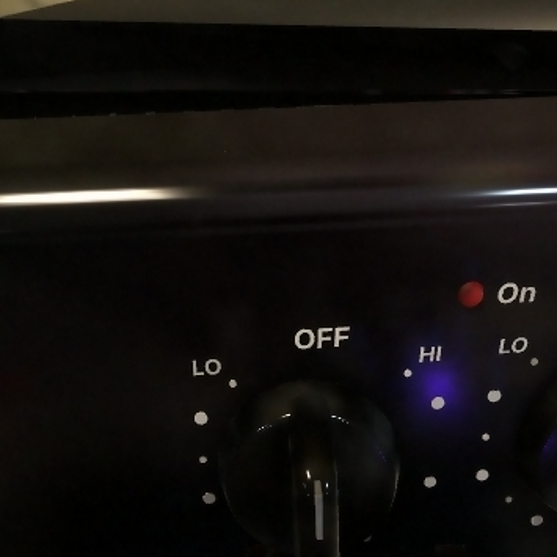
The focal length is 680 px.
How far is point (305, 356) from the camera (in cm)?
15.8
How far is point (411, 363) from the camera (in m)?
0.162
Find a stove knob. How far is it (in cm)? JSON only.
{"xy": [320, 482], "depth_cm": 13.8}
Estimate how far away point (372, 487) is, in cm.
16.2
